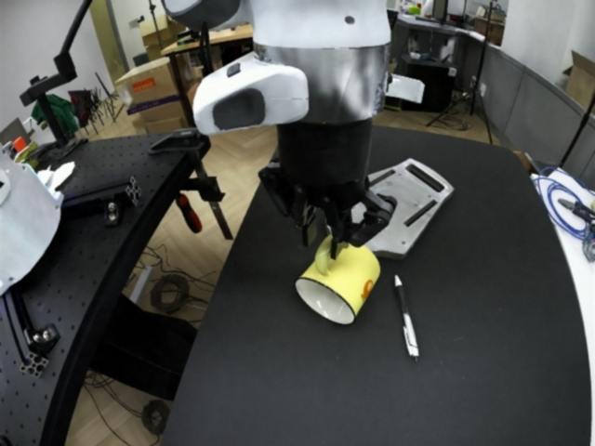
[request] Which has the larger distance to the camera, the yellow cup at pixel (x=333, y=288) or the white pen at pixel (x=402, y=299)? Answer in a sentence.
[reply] Of the yellow cup at pixel (x=333, y=288) and the white pen at pixel (x=402, y=299), the more distant from the viewpoint is the white pen.
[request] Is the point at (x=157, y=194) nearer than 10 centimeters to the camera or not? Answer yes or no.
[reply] no
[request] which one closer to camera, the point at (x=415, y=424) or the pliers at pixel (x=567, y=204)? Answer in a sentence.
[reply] Of the point at (x=415, y=424) and the pliers at pixel (x=567, y=204), the camera is closer to the point at (x=415, y=424).
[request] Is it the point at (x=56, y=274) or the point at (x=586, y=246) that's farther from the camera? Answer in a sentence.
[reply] From the camera's viewpoint, the farther of the point at (x=56, y=274) and the point at (x=586, y=246) is the point at (x=586, y=246).
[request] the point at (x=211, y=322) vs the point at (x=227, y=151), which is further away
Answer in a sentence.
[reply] Checking the point at (x=211, y=322) against the point at (x=227, y=151), the farther from the camera turns out to be the point at (x=227, y=151).
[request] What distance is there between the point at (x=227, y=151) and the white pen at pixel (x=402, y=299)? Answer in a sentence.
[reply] The distance of the point at (x=227, y=151) from the white pen at pixel (x=402, y=299) is about 186.7 centimeters.
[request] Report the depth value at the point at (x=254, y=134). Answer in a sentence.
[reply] From the viewpoint of this photo, the point at (x=254, y=134) is 210.0 centimeters away.
